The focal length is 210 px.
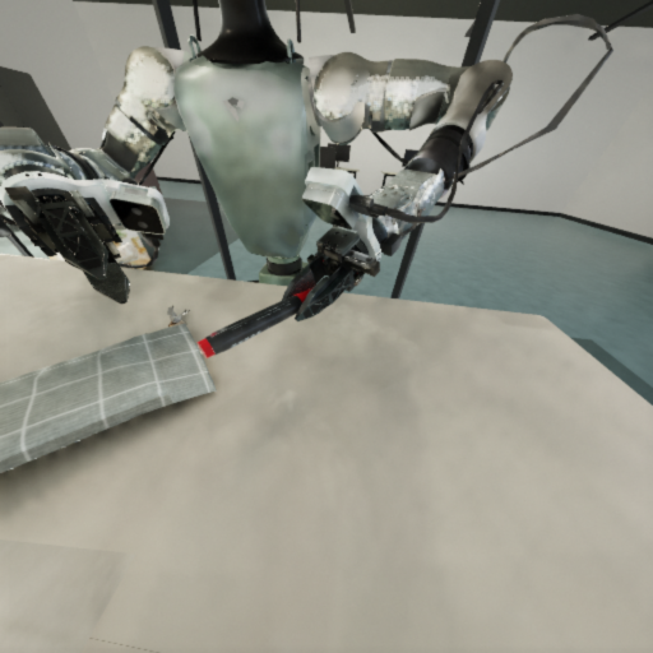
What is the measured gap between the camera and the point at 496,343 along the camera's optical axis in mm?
317

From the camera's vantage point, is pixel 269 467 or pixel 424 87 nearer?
pixel 269 467

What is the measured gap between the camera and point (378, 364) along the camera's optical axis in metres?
0.27

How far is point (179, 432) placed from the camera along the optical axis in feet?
0.63

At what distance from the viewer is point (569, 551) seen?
147 millimetres

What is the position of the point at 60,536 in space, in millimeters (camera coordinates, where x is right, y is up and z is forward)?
(-178, -140, 138)

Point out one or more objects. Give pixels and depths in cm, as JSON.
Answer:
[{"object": "black marker", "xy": [245, 328], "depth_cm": 17.2}, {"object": "grey plaid pouch", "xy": [60, 392], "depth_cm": 18.0}]

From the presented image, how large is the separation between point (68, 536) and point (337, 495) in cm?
18.4

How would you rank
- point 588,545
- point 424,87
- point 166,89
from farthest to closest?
point 166,89 → point 424,87 → point 588,545

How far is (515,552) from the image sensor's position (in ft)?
0.48

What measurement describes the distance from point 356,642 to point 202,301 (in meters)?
0.40

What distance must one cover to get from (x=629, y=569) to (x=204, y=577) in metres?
0.29

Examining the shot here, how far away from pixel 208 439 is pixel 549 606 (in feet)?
0.86

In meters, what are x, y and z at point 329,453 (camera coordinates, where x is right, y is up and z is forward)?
(0.003, -0.115, 0.186)

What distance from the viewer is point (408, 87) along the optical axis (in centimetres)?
26.4

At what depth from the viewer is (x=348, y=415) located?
0.705 feet

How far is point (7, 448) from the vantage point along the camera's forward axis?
14.6 cm

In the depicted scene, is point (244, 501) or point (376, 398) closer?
point (244, 501)
